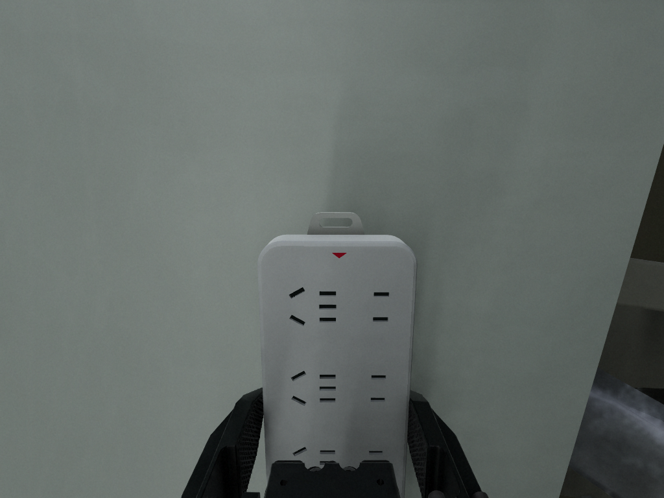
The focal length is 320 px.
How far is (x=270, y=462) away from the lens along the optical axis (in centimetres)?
15.4

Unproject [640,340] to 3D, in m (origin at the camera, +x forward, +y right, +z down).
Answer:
(0.532, 0.512, 0.152)

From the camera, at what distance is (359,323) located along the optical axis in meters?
0.141

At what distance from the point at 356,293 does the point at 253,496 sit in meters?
0.077

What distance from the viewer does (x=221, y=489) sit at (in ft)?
0.386

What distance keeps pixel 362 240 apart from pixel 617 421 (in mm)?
310

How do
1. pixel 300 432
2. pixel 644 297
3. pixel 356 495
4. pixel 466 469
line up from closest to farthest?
pixel 356 495 < pixel 466 469 < pixel 300 432 < pixel 644 297

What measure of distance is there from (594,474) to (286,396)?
321 mm

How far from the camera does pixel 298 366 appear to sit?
0.474 ft

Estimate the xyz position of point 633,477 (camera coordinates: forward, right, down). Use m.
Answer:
(0.267, 0.250, 0.190)

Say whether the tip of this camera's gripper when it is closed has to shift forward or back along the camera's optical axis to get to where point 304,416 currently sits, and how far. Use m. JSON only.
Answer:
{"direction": "back", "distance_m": 0.025}

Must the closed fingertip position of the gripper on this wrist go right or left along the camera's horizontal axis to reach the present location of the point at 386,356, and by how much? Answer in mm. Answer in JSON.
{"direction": "right", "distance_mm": 22}

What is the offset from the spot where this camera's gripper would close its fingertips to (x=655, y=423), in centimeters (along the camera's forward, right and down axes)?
(8.9, 26.2, 6.6)

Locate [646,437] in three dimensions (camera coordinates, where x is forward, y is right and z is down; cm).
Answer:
(26.1, 25.6, 15.3)

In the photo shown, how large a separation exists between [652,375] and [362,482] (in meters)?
0.718

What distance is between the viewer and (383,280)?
13.7 centimetres

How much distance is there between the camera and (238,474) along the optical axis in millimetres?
122

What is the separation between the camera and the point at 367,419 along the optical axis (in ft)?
0.492

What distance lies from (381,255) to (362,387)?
0.062 meters

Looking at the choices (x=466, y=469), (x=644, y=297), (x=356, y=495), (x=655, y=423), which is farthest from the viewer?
(x=644, y=297)

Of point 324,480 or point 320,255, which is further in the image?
point 320,255

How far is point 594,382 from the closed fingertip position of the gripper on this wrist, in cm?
27.8

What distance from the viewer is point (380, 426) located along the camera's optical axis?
0.151 metres

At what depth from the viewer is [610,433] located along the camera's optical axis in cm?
27.7

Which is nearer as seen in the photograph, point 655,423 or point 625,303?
point 655,423

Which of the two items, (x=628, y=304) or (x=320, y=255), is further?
(x=628, y=304)

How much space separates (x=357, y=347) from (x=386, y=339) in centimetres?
1.3
